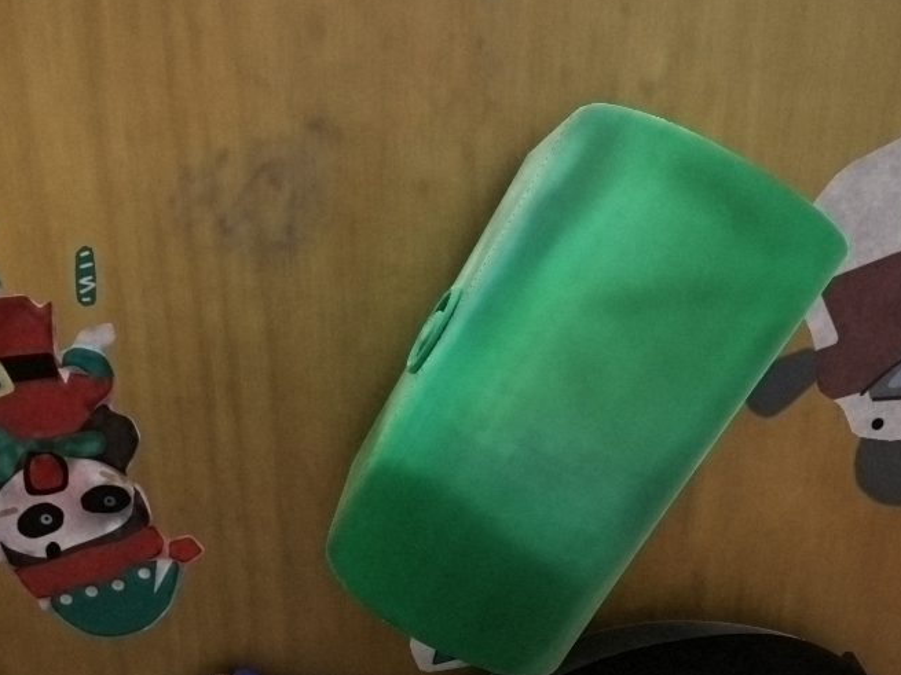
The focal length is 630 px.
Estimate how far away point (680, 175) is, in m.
0.136
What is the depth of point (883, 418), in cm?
24.8
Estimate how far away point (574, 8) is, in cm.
20.5
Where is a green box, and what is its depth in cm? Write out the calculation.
Location: (693, 281)
Opposite edges: (391, 625), (726, 150)
Span in the image = √((726 − 391)² + (625 − 150)²) = 581 px
Real span ≈ 13.4 cm
Depth = focal length × real span / span in the image = 630 × 13.4 / 581 = 14.5 cm
